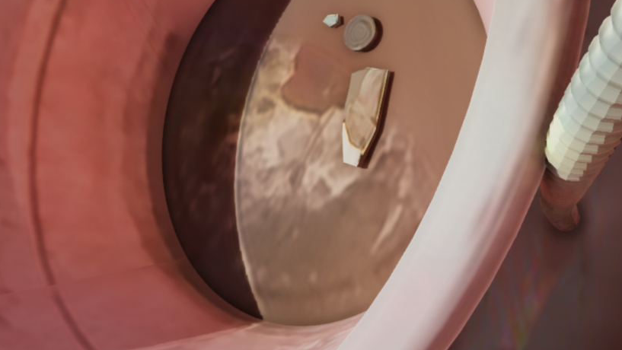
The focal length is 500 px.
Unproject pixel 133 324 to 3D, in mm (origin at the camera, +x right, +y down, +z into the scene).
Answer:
(-132, 112, 378)

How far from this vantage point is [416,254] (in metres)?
0.14

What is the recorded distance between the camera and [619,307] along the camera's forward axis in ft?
0.87

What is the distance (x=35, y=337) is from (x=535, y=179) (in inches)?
13.53

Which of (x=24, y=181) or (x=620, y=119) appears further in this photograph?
(x=24, y=181)

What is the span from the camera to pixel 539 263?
0.29 meters

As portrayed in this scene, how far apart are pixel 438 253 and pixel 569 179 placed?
1.55 inches

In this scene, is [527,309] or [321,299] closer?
[527,309]

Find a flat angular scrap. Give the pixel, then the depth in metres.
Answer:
(365,113), 0.361 metres

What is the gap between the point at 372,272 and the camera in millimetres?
348

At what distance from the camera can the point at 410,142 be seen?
1.128 feet

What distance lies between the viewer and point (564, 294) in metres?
0.28

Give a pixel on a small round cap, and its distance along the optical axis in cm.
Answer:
(366, 34), 37.3 cm

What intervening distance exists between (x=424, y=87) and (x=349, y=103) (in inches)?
2.25

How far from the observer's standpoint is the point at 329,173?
0.38 m

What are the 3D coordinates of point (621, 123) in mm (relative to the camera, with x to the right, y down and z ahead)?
(64, -11, 99)

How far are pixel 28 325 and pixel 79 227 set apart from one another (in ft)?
0.33

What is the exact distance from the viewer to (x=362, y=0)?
0.39 meters

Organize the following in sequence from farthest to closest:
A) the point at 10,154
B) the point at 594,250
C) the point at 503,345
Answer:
the point at 10,154, the point at 503,345, the point at 594,250
